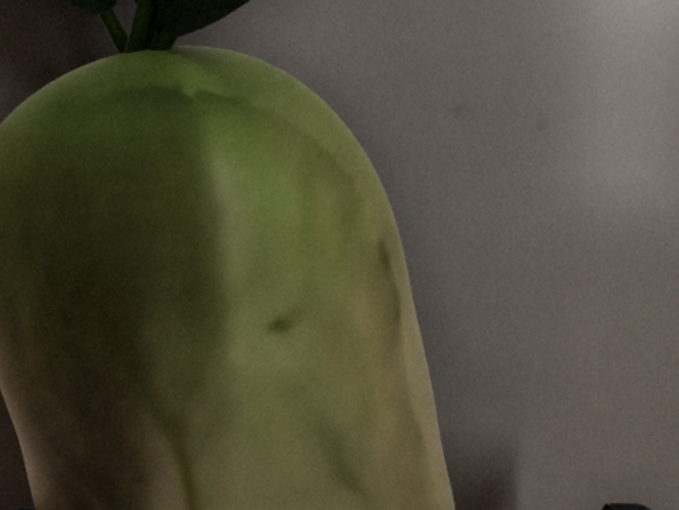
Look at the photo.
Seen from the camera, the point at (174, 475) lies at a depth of 7 centimetres.
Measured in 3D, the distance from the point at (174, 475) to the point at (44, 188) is 3 centimetres.
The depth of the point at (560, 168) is 11 centimetres.
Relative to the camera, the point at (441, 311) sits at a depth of 11 centimetres.
